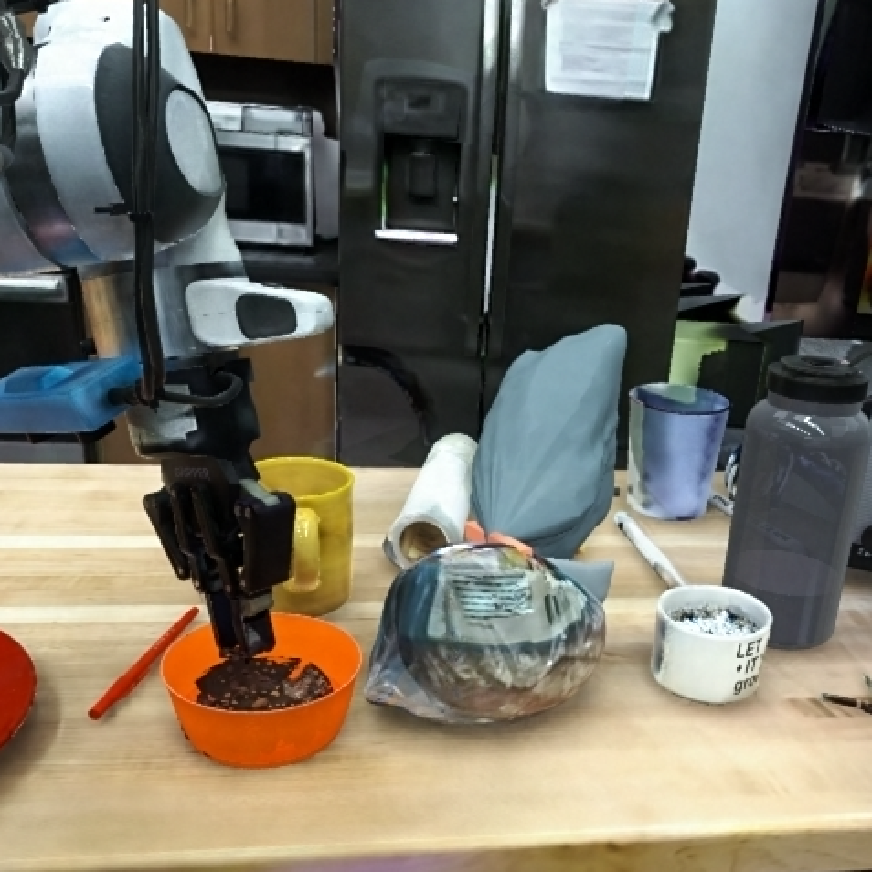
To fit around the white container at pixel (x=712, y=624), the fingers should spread 7.6 cm.
